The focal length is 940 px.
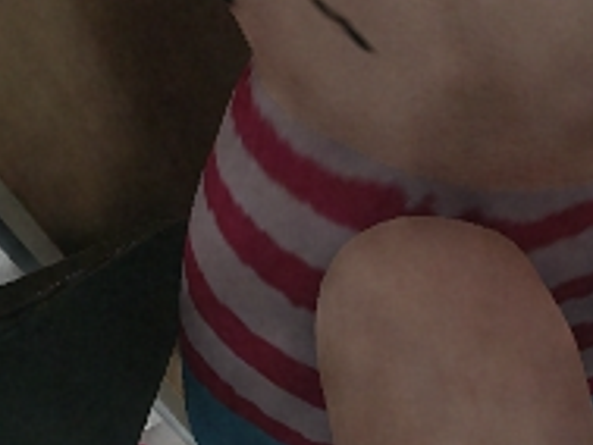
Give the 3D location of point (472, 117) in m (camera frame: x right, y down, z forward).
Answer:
(0.016, -0.010, 0.087)

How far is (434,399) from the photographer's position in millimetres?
89

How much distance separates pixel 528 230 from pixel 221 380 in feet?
0.156

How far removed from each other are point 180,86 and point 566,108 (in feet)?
0.274

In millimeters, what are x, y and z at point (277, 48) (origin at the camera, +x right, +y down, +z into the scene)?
(-2, -19, 101)

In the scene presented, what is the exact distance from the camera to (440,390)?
0.089 m

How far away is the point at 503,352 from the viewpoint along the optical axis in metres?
0.090

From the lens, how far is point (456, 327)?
0.300ft

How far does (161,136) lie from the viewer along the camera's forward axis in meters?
0.151

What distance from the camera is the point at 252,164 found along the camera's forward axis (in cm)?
11.5

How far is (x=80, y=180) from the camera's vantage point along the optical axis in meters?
0.139

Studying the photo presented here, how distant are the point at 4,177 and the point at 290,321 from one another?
1.67 inches

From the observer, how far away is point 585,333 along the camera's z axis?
0.115 meters

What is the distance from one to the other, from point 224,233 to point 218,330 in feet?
0.042

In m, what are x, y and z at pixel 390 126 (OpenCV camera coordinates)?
(0.010, -0.010, 0.095)

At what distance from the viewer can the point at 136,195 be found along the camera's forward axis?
151 millimetres
